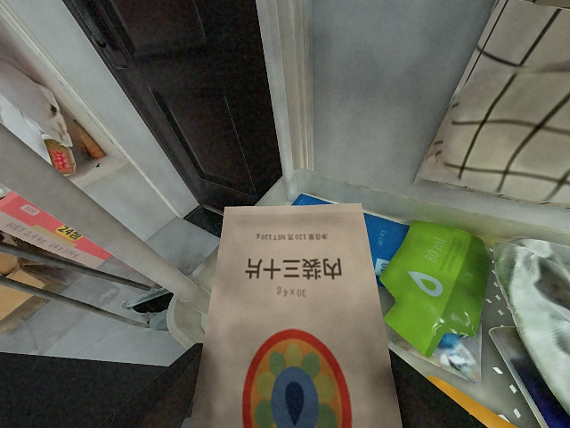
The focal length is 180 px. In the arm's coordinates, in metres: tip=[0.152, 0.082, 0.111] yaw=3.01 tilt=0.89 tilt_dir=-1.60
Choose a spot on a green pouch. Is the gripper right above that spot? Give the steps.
Green pouch: at (435, 275)
Going straight down, the gripper lands at: (297, 361)
Error right in the image ~ 0.130 m
Error up in the image ~ 0.059 m
Image right, in the arm's axes = (cos(yaw), sin(yaw)) = (cos(3.01), sin(3.01)) = (-0.991, 0.131)
Image up, in the arm's axes = (-sin(yaw), cos(yaw)) = (-0.131, -0.991)
Move = error right * image right + error up * image up = 0.130 * (-0.991, 0.131) + 0.059 * (-0.131, -0.991) = (-0.137, -0.041) m
Target = tip + move = (0.152, 0.082) + (-0.137, -0.041) = (0.015, 0.041) m
Distance to move = sqrt((-0.137)**2 + (-0.041)**2) = 0.143 m
Lined up (within 0.02 m)? 0.143 >= 0.02, so no
